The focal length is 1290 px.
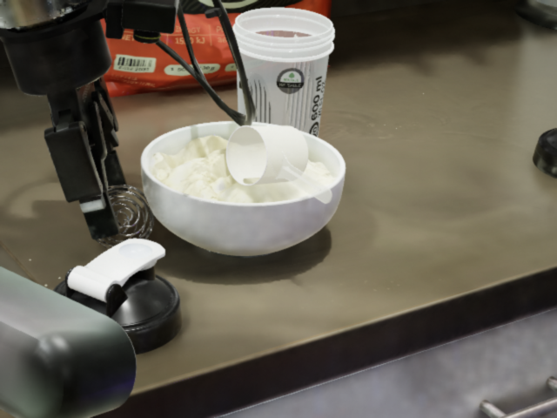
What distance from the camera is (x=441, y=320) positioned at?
100.2 cm

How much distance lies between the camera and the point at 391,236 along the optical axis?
42.77 inches

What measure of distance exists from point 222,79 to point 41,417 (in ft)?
3.311

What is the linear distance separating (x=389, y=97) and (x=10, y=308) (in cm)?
102.0

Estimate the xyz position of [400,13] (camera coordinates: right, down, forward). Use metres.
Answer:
(0.156, -0.250, 1.651)

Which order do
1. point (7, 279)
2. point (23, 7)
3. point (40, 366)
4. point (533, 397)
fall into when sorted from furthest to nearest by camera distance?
point (533, 397) > point (23, 7) > point (7, 279) > point (40, 366)

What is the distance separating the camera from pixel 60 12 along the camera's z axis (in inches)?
36.29

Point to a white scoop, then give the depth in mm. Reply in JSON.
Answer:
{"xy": [279, 159], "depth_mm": 993}

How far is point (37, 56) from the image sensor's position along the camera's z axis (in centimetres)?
93.8

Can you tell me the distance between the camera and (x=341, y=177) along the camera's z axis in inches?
40.28

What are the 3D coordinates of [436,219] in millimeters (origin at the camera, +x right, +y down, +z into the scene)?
(137, 9, 1120)

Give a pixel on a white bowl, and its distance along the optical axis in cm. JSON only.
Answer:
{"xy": [229, 219], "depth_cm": 97.6}

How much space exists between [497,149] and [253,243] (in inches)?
14.59

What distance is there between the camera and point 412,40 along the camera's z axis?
1.556m

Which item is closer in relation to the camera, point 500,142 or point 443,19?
point 500,142

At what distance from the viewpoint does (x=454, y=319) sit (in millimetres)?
1009

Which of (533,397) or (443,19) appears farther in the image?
(443,19)

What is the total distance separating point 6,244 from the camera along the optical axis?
1.042m
